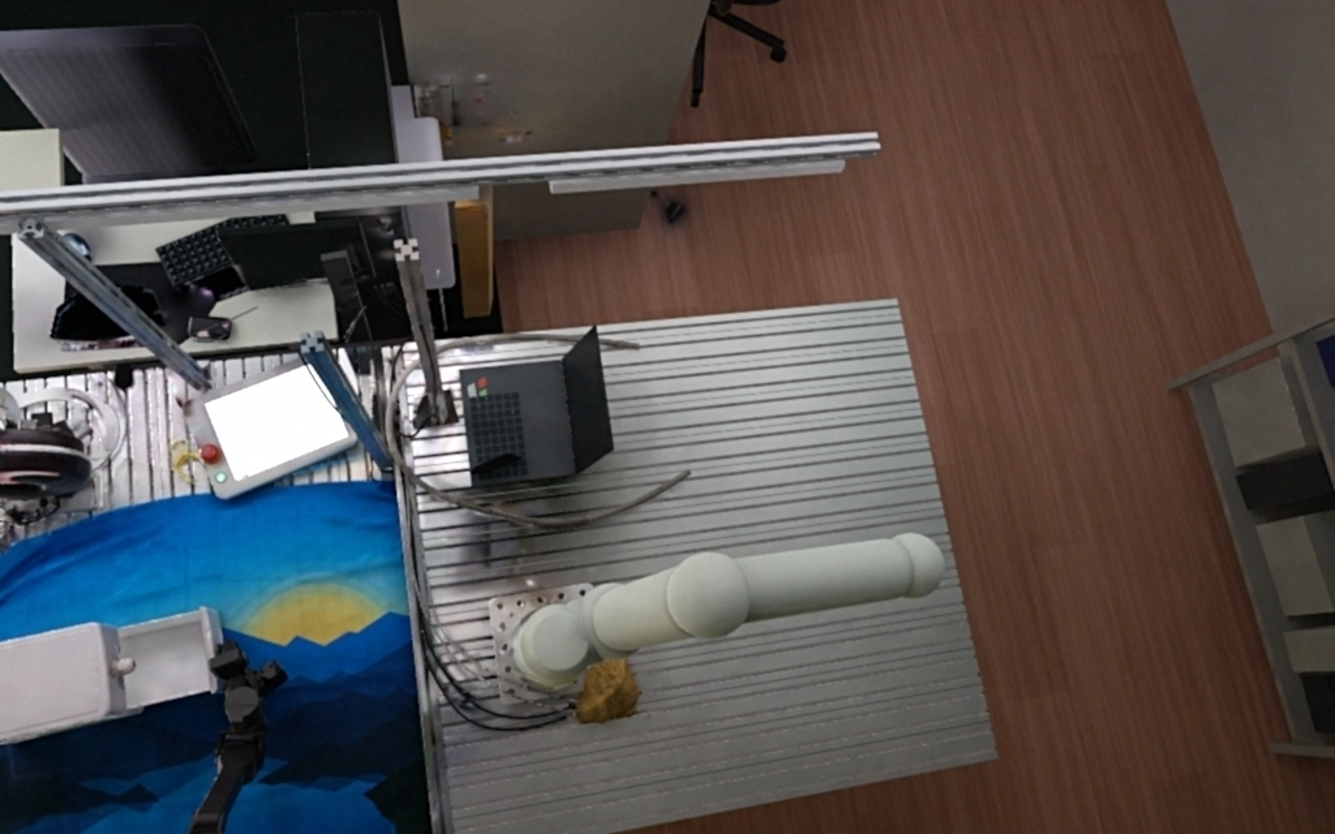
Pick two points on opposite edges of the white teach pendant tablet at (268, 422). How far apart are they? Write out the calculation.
Physical size: about 23.0 cm
Edges: (250, 376), (289, 474)
Size in the image = sqrt((289 - 250)^2 + (474 - 376)^2) = 105 px
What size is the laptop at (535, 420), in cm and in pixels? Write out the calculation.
Physical size: about 26.6 cm
Edges: (527, 362), (544, 479)
Size in the image = sqrt((544 - 527)^2 + (479 - 362)^2) = 118 px
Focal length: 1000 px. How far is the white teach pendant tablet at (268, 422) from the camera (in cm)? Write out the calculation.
Distance = focal length * physical size / size in the image = 1000 * 23.0 / 105 = 219.0 cm
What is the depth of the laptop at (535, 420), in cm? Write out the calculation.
Distance = focal length * physical size / size in the image = 1000 * 26.6 / 118 = 225.4 cm
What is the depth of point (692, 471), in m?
2.23
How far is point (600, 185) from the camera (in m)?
1.55
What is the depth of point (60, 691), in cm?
179.7
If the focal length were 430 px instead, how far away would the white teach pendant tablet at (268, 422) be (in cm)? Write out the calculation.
Distance = focal length * physical size / size in the image = 430 * 23.0 / 105 = 94.2 cm
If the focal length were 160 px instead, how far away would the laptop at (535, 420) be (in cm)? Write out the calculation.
Distance = focal length * physical size / size in the image = 160 * 26.6 / 118 = 36.1 cm
